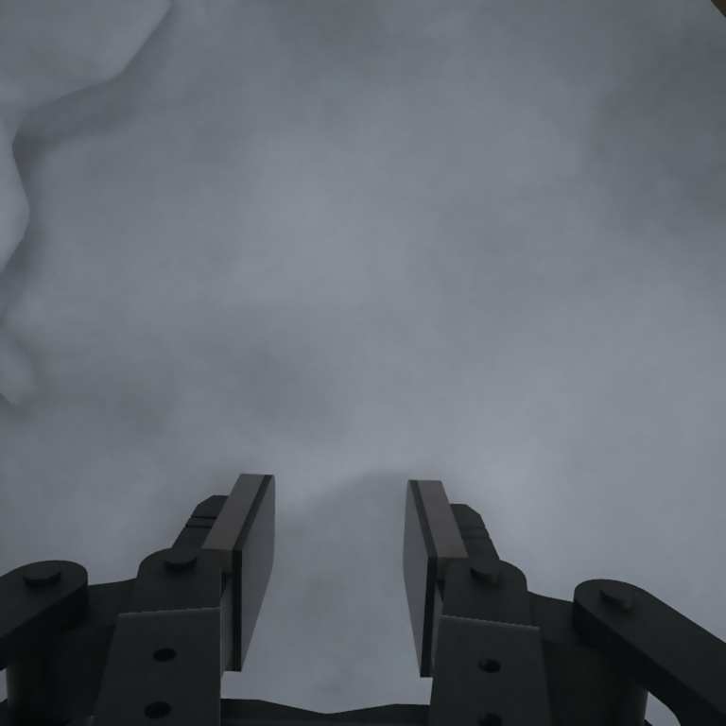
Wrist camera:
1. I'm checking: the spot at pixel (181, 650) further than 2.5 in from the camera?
Yep.
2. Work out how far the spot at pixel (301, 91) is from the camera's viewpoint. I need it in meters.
About 0.152 m.
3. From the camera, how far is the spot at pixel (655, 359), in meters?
About 0.158 m.
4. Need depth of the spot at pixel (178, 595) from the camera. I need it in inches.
About 4.0 in.
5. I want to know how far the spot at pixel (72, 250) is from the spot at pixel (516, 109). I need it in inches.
About 4.0 in.
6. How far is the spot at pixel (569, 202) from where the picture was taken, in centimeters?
About 15.5 cm.
